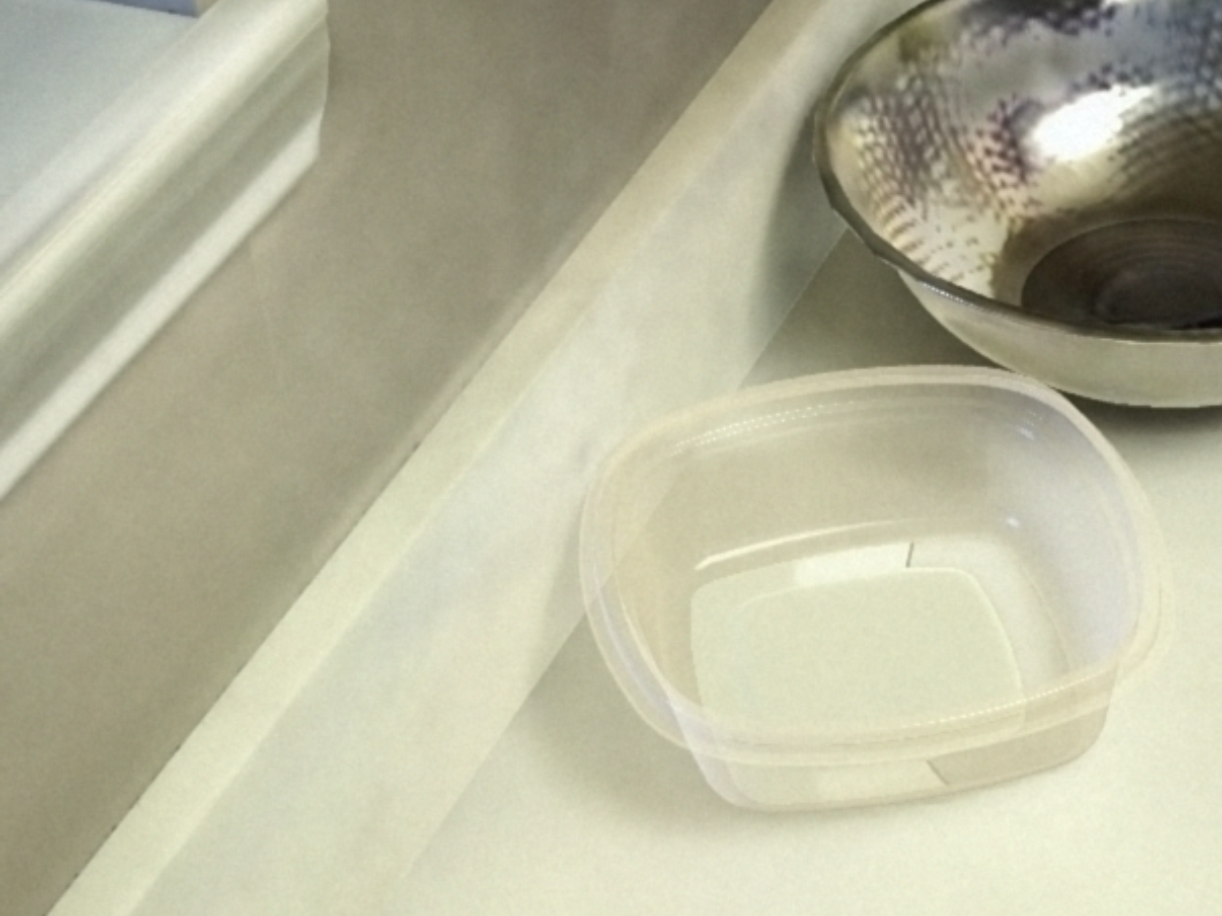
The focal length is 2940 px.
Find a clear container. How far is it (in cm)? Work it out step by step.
Pixel: (738, 667)
Endpoints: (593, 632), (1163, 538)
Apparent size = √((1163 − 593)² + (632 − 538)²) = 578 px
True size ≈ 18.3 cm
Distance from the camera = focal length × true size / apparent size = 2940 × 18.3 / 578 = 93.1 cm
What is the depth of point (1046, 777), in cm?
93.2
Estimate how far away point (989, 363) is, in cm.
110.1
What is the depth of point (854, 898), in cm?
89.6
